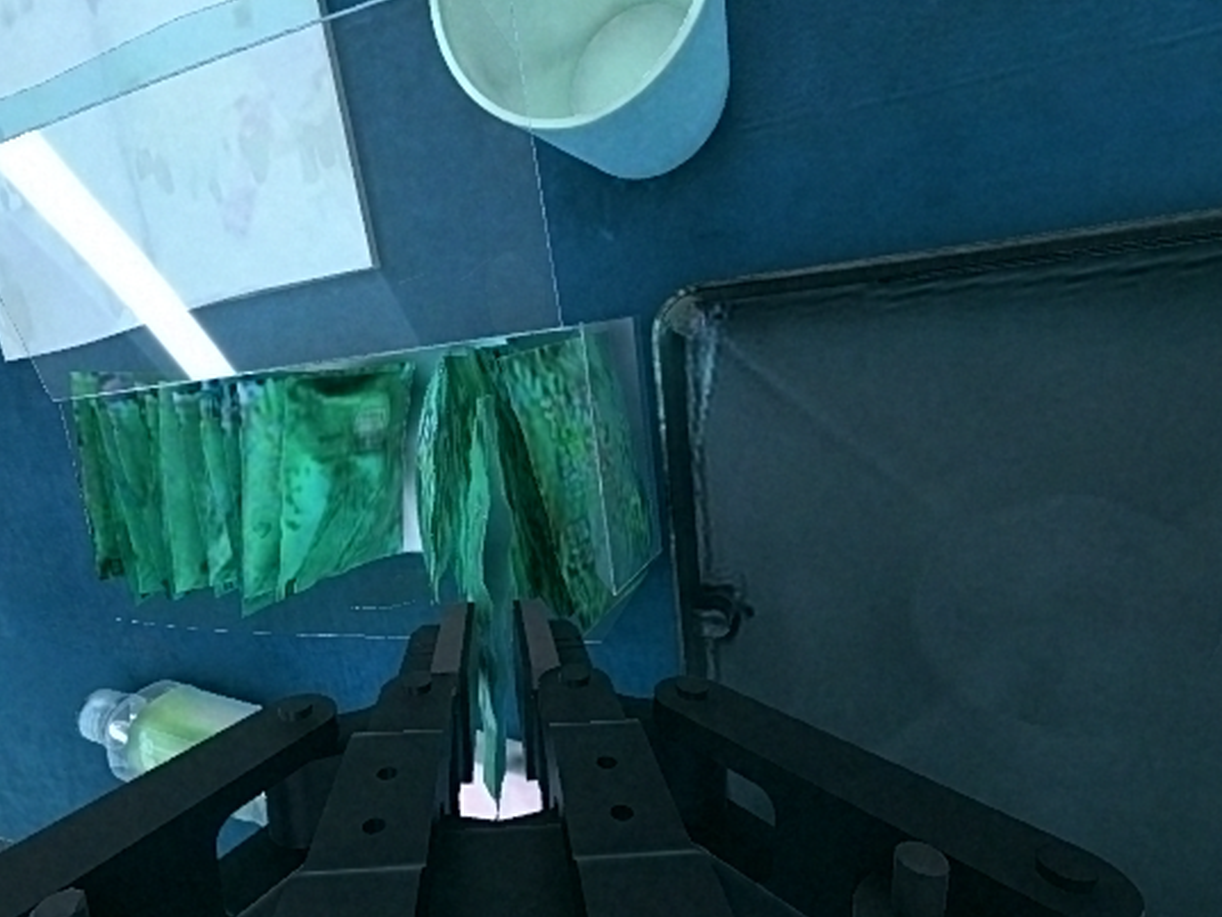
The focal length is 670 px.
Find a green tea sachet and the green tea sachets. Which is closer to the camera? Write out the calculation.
Green tea sachet: at (493, 587), depth ≈ 15.9 cm
Green tea sachets: at (92, 468), depth ≈ 30.9 cm
Compare the depths: 15.9 < 30.9
Closer: green tea sachet
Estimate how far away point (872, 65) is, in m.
0.238
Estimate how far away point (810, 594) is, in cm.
28.3
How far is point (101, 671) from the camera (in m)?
0.483
